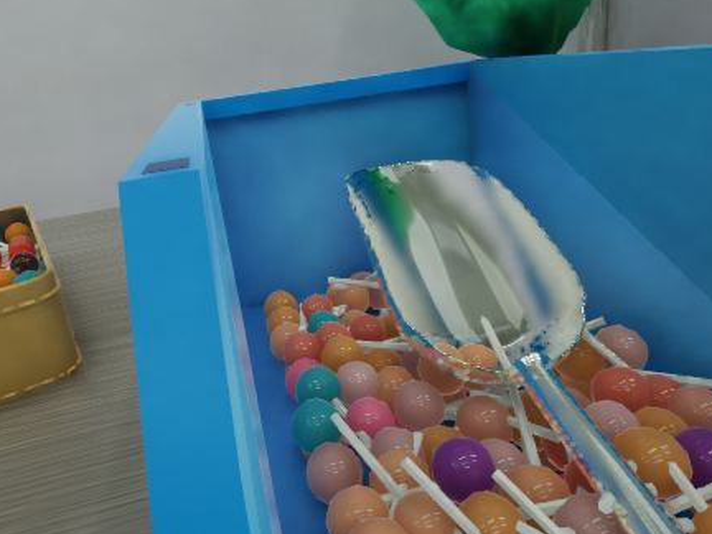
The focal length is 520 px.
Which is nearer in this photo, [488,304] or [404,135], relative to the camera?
[488,304]

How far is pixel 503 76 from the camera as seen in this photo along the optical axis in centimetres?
23.2

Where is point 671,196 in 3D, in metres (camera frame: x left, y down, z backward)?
(-0.092, -0.022, -0.166)

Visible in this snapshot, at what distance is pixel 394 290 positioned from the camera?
0.598 ft

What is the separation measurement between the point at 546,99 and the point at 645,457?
13.4 cm

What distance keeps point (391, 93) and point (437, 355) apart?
0.500 feet

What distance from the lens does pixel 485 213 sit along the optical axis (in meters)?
0.20

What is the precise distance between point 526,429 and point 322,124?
0.16 m

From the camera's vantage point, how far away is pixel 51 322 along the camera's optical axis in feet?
0.69

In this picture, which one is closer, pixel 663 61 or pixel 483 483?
pixel 483 483

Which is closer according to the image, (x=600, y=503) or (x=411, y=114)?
(x=600, y=503)

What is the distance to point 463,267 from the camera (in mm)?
199

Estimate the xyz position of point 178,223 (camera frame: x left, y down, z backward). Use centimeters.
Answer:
(2.1, -0.5, -5.8)

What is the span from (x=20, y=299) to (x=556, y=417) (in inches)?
7.85

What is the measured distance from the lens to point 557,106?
0.20m

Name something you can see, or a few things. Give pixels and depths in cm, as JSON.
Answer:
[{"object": "silver metal scoop", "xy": [454, 262], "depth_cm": 20.0}]

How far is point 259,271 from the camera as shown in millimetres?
253

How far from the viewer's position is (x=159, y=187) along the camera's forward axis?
5.9cm
